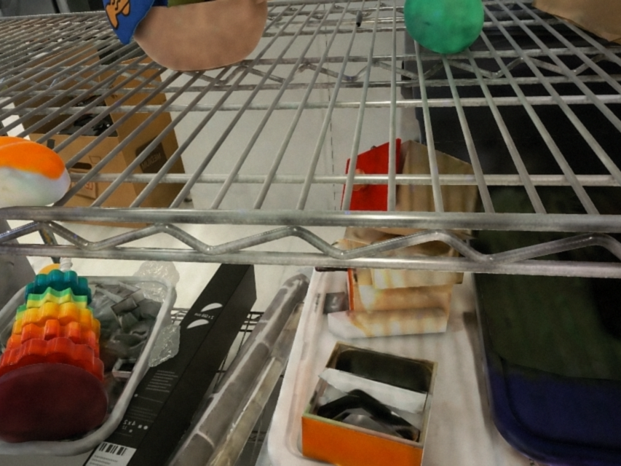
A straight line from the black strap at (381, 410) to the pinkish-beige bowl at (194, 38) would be 16.2in long.
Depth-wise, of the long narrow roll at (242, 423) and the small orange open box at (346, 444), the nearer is the small orange open box.
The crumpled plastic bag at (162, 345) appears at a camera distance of 29.4in.
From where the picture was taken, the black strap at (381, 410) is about 20.5in away.
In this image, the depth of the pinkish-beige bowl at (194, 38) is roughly 14.2in.
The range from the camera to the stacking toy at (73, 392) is 24.5in.
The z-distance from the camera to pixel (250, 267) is 37.1in.
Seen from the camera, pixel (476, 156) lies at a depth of 9.3in.
